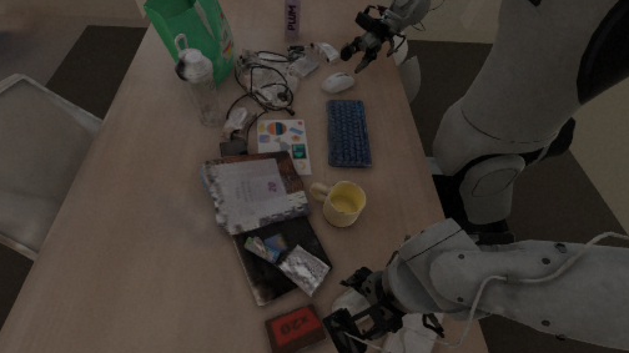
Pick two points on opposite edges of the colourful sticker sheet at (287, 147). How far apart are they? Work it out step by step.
Real size ~ 15.1 cm
Edge pixels: (258, 147), (307, 147)
Size in the image = 307 - 258 = 49 px
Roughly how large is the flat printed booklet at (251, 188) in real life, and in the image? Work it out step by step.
Real size ~ 24.1 cm
Edge pixels: (213, 200), (299, 175)
Size in the image = sqrt((299 - 213)**2 + (200 - 175)**2) = 90 px
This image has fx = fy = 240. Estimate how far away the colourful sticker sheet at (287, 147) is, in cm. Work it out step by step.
Depth = focal length * real size / size in the image = 240 * 15.1 / 49 = 74.0 cm
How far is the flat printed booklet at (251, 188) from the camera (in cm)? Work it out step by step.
Depth = focal length * real size / size in the image = 240 * 24.1 / 90 = 64.3 cm
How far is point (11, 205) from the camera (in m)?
0.591
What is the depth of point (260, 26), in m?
1.068
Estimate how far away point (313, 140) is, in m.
0.779
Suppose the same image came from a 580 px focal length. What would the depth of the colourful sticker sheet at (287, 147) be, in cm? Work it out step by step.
Depth = focal length * real size / size in the image = 580 * 15.1 / 49 = 178.7 cm
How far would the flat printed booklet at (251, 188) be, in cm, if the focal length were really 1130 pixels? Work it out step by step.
Depth = focal length * real size / size in the image = 1130 * 24.1 / 90 = 302.6 cm
